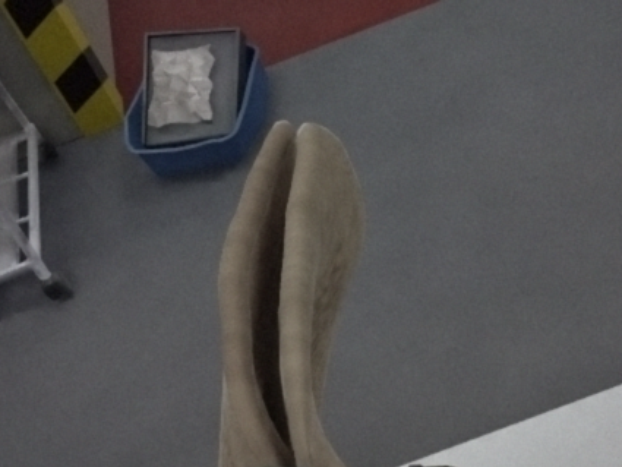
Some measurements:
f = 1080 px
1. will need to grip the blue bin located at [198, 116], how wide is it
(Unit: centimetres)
It's about 25.4 cm across.
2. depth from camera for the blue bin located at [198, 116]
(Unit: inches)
Close to 78.4 in.
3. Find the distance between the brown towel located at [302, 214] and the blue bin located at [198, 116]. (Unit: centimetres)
Estimated: 190.8 cm.
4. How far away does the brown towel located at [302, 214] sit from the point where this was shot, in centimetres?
Somewhere near 13.6 cm.
